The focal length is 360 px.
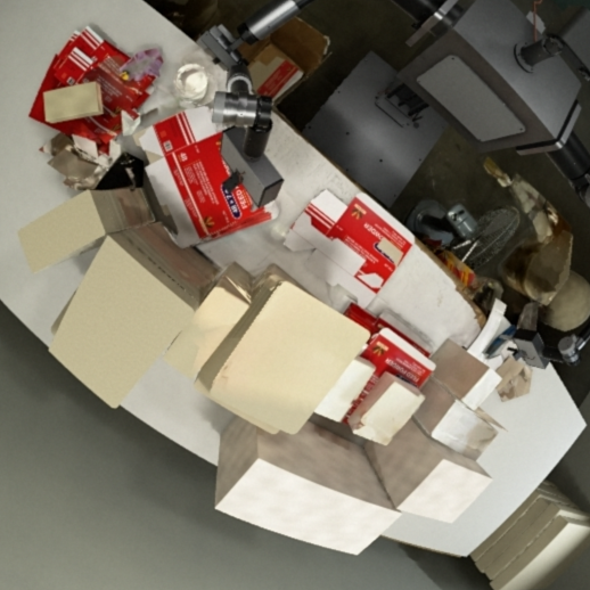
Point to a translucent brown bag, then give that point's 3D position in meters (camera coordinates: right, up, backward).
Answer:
(548, 280), at (1.412, 0.044, -1.691)

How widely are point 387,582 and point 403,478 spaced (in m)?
1.40

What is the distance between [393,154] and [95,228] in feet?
4.14

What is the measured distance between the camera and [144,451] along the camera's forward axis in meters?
1.64

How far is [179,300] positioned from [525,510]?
2412 mm

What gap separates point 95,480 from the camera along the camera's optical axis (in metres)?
1.26

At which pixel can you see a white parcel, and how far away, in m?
[328, 499], 0.834 m

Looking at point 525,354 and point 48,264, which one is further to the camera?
point 525,354

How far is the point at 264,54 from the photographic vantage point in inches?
62.56

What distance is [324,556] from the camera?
5.450 feet

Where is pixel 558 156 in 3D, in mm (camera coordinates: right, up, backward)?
(589, 299, -619)

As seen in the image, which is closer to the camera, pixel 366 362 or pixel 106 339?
pixel 106 339

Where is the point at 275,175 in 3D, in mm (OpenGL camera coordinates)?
(-39, 217, -644)

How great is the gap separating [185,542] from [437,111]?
1.80 metres

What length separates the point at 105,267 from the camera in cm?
63.3

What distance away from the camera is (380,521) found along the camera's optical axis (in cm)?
88.2

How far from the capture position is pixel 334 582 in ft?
4.88

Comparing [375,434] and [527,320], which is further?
[527,320]

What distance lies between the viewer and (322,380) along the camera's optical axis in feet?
2.54
